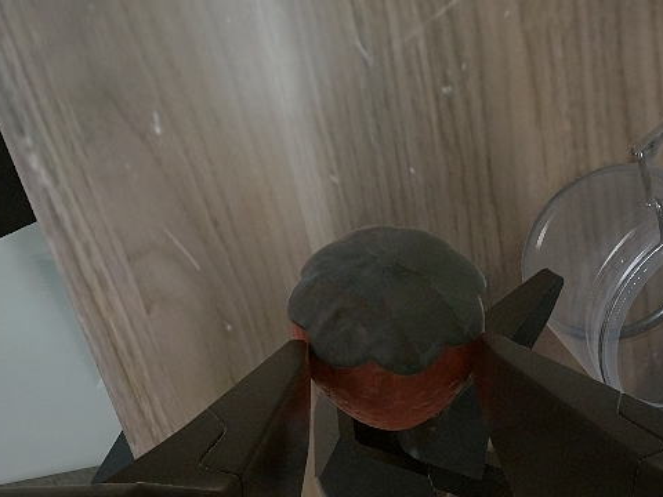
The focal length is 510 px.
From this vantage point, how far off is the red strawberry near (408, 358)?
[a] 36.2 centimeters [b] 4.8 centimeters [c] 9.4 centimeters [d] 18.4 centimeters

[c] 9.4 centimeters

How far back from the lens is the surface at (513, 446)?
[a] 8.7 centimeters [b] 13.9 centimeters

[a] 8.7 centimeters

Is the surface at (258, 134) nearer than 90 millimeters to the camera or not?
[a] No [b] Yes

[a] No

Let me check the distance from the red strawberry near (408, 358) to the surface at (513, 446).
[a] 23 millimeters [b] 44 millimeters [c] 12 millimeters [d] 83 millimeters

[a] 23 millimeters

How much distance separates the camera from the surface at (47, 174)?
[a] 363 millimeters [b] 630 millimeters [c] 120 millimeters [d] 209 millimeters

[d] 209 millimeters

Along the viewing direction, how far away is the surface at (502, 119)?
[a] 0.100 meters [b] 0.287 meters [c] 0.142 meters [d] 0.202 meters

[d] 0.202 meters

